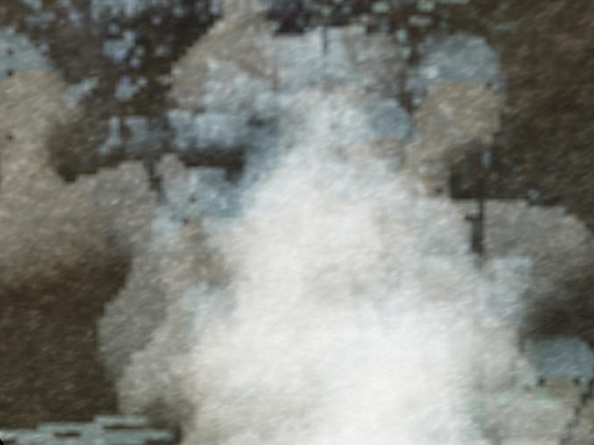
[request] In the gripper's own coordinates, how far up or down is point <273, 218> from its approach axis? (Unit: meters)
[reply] Move 0.034m down.
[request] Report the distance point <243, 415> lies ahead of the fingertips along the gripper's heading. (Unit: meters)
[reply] 0.102m ahead.
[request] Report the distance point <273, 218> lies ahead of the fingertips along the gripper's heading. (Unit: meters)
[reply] 0.103m ahead.
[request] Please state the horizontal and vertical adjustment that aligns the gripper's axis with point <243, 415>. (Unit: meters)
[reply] Move 0.003m right and 0.096m down.
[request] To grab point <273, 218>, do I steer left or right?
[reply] It's right for point <273, 218>.
